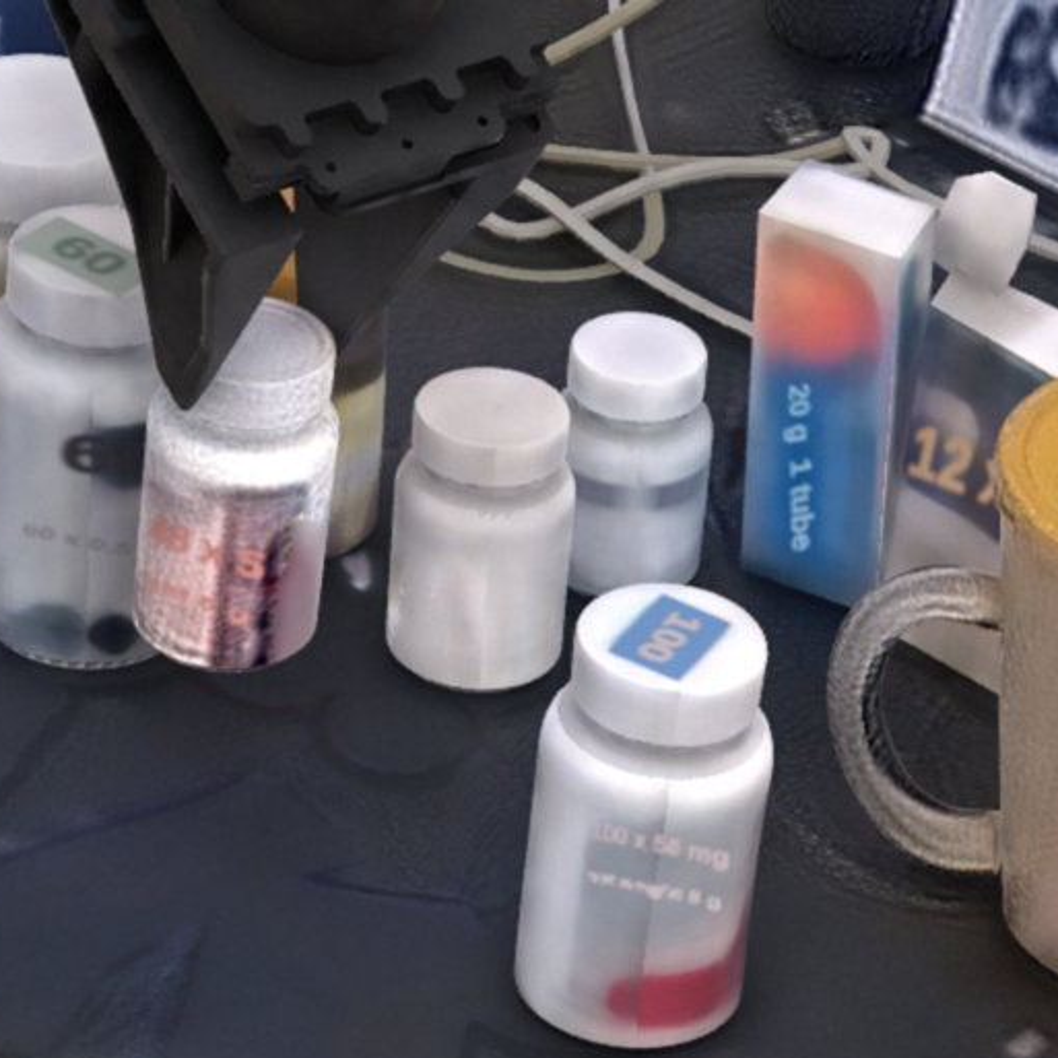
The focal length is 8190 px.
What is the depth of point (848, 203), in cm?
186.5
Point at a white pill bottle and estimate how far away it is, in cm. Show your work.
Location: (663, 962)
Endpoints: (526, 854), (752, 885)
Size in pixels = √((752 - 526)² + (885 - 854)²) = 228 px
Actual size ≈ 4.9 cm
Depth = focal length × actual size / size in pixels = 8190 × 4.9 / 228 = 176.0 cm
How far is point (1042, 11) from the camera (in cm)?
206.7
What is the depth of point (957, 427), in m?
1.865
